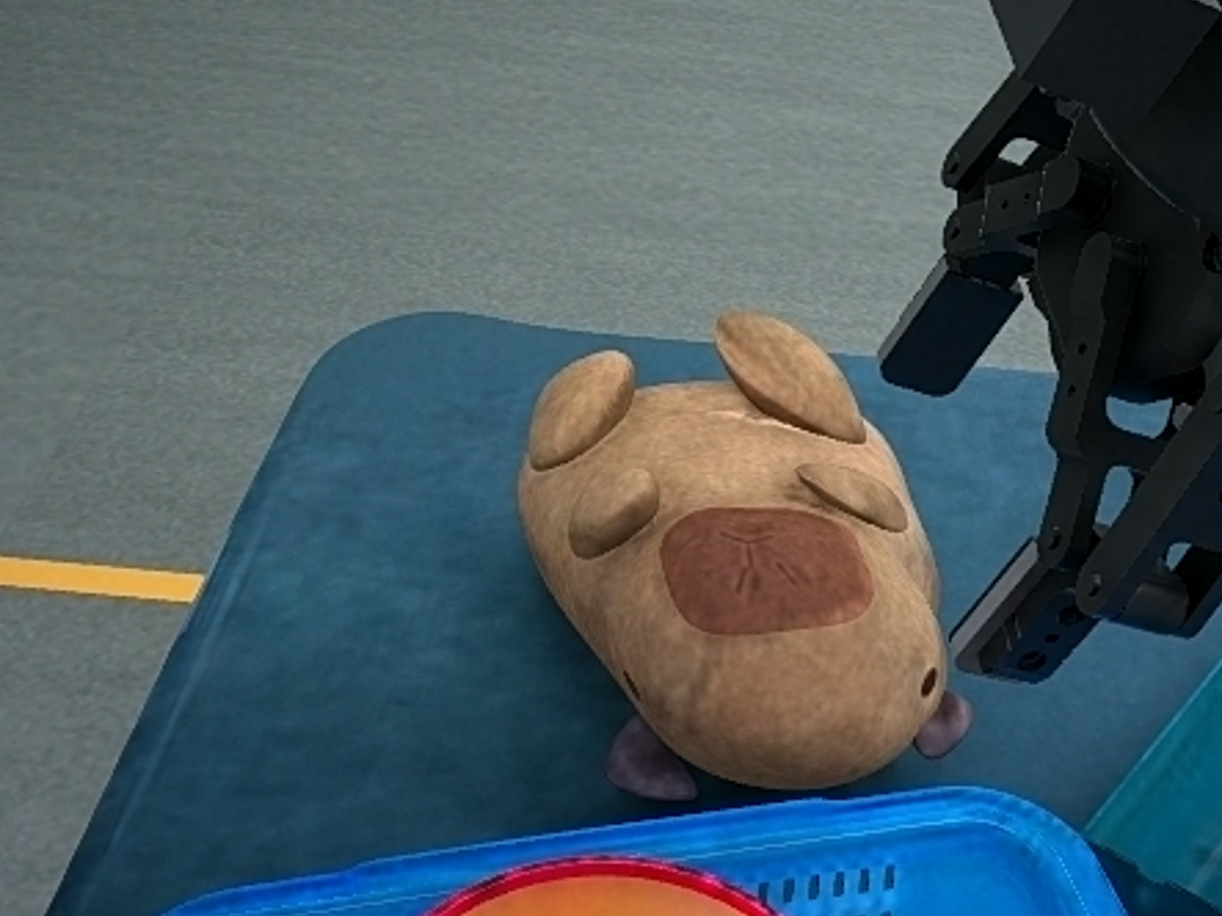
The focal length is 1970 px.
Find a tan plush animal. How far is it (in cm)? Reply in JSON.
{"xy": [782, 531], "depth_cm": 65.7}
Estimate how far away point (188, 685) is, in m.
0.720
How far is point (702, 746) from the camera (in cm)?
63.8
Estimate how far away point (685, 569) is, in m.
0.642
